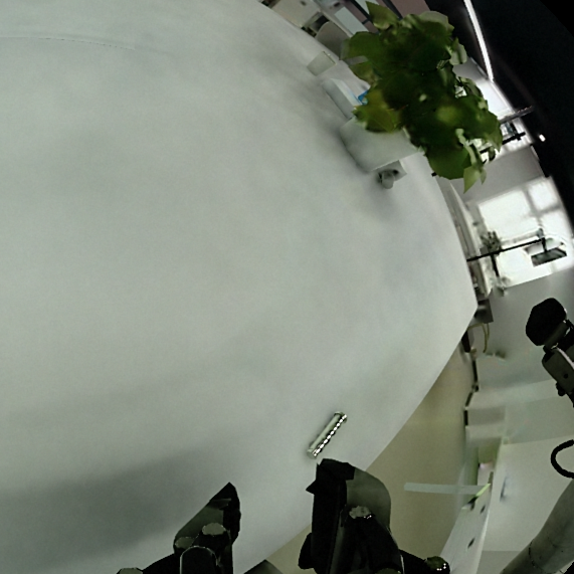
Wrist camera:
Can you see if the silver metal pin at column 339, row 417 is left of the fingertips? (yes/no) no
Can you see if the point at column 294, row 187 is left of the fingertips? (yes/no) no
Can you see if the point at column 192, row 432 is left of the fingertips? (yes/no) yes
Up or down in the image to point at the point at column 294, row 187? up
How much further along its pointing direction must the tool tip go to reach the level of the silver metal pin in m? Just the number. 0.149
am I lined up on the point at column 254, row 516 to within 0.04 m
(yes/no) no
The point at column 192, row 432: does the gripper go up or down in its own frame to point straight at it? up
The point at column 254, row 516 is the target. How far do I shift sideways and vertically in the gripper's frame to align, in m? left 0.009; down 0.072
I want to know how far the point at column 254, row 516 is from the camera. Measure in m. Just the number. 0.193
